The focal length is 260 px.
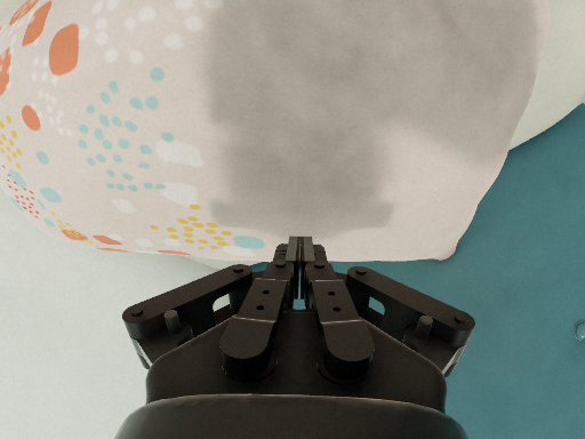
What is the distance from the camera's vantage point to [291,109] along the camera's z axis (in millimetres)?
119

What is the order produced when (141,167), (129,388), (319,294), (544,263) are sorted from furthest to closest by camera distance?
(129,388) → (544,263) → (141,167) → (319,294)

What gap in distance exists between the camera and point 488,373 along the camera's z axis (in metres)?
0.23

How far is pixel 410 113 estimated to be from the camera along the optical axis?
0.391 ft

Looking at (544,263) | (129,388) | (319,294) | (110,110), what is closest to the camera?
(319,294)

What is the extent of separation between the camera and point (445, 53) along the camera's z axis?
95 millimetres

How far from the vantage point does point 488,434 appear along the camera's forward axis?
18.0 cm

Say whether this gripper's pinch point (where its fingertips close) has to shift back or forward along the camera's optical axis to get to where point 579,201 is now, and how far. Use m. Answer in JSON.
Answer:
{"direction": "forward", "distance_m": 0.059}

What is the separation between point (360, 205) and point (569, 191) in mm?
388

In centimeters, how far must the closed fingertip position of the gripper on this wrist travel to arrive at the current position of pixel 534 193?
39.7

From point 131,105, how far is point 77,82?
0.142 feet

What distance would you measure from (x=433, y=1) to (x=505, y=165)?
0.38 metres

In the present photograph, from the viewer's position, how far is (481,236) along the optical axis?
0.32m

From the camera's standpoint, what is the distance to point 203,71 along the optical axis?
0.336 ft

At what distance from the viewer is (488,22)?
8.4 cm

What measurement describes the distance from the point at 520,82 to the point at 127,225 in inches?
12.40

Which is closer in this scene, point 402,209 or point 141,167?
point 141,167

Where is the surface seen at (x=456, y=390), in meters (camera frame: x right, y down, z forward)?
(0.223, 0.233, 0.246)

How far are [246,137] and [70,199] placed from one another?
0.549ft

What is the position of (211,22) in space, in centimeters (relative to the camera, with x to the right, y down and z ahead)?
(-3.6, -8.9, 8.8)

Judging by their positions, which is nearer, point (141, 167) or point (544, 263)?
point (141, 167)

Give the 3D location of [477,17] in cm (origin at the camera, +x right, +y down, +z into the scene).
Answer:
(10.1, -11.0, 8.4)

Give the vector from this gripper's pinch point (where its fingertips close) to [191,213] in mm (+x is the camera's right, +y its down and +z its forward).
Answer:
(-78, -26, 25)

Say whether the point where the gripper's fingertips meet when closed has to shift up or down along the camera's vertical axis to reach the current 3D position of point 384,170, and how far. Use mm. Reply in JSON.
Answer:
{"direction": "up", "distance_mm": 50}

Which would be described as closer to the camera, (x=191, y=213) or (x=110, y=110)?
(x=110, y=110)

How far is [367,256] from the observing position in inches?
10.23

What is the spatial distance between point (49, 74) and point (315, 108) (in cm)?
16.6
